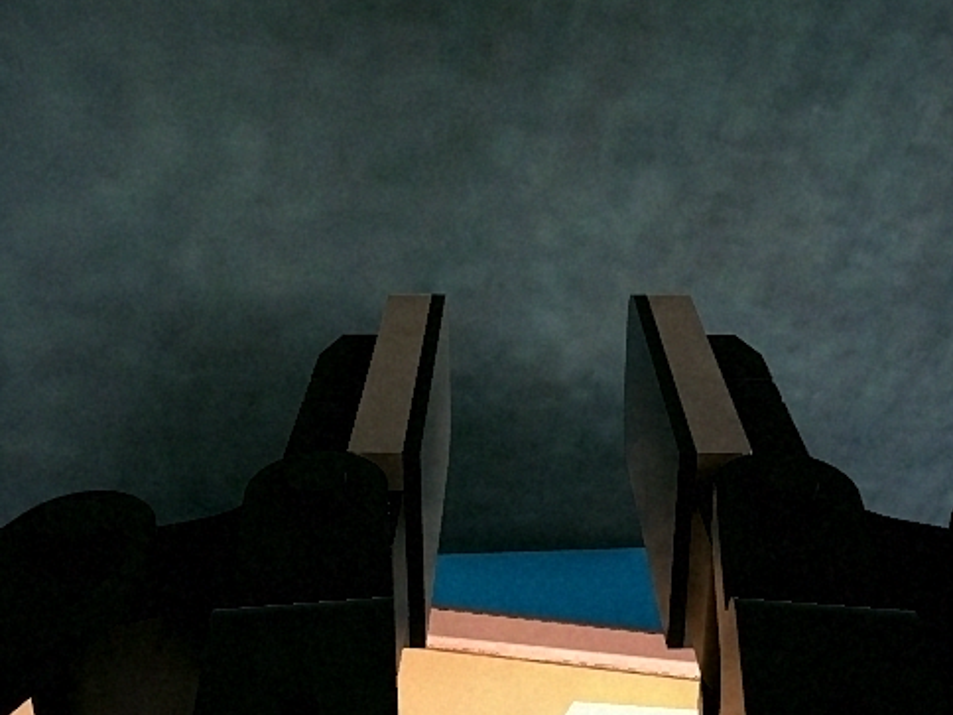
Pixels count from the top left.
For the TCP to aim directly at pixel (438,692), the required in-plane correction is 14 millimeters to the left and 68 millimeters down.
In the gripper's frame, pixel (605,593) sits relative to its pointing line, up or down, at 102 millimeters down.
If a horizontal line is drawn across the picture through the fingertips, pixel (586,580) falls below it.
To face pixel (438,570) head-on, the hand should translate 18 millimeters to the left and 93 millimeters down.
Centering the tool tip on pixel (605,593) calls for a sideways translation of 18 millimeters to the right.
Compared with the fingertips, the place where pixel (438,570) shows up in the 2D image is lower.
